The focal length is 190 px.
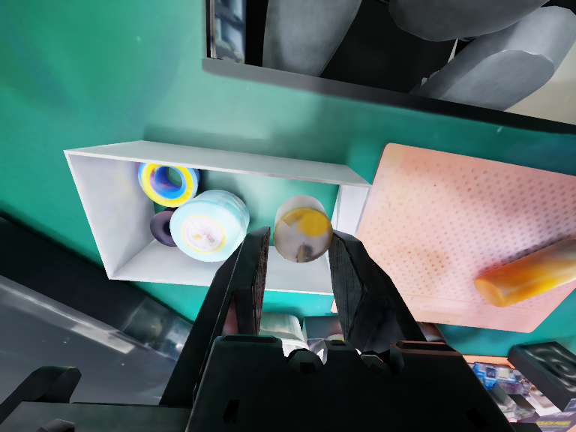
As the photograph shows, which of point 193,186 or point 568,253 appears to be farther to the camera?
point 568,253

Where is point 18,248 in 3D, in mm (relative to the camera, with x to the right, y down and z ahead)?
(-224, 27, 161)

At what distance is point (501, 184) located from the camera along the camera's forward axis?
170 mm

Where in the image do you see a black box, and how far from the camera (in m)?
(540, 364), 0.240 m

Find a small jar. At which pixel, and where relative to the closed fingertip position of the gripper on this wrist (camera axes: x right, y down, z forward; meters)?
[294, 232], offset (-0.004, 0.003, -0.014)

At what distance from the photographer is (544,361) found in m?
0.243

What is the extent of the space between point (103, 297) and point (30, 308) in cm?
4.5

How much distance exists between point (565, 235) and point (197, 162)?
1.117 ft

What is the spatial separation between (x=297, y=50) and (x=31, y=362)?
1.428ft

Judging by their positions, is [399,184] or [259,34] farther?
[259,34]

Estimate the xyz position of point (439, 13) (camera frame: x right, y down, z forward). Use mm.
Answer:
(138, -184, 177)

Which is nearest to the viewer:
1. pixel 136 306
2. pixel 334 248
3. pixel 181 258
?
pixel 334 248

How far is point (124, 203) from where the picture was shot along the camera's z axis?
0.140m

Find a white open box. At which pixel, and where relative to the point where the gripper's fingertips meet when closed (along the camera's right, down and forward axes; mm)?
(114,193), offset (-125, -20, 25)

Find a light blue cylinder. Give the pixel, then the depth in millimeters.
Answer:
(193, 222), 135 millimeters

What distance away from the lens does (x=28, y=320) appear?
16.5 cm

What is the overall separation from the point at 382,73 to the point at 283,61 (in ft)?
2.373

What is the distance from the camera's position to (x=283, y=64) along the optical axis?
0.263 m

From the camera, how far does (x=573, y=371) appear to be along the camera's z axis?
22.9cm

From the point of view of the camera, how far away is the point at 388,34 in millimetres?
717

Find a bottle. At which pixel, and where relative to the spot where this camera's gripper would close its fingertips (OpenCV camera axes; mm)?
[562,260], offset (240, 35, 69)

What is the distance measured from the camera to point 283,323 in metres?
0.214
